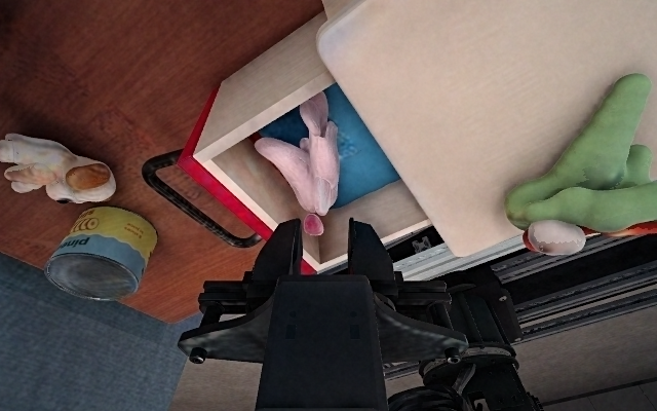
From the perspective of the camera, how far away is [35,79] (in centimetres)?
19.7

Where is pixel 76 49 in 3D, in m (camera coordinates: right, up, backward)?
(-0.149, 0.092, -0.187)

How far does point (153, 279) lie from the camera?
0.34 meters

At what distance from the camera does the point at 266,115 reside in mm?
135

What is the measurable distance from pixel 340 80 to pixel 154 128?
17.2cm

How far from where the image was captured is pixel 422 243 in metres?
0.38

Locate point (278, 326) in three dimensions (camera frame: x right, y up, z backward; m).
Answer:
(-0.013, -0.031, -0.081)

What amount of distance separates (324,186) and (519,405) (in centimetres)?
28.7

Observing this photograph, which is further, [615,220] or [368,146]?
[368,146]

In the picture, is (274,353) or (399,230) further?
(399,230)

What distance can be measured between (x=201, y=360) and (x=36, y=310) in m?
0.35

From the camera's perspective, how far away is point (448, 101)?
0.12 meters

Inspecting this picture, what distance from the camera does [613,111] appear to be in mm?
117

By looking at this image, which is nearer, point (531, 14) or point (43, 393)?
point (531, 14)

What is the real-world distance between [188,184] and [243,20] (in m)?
0.14

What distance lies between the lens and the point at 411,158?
13.6cm

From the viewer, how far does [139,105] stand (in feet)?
0.70

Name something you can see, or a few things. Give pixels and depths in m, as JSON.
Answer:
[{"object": "green plush toy", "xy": [548, 210], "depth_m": 0.124}]
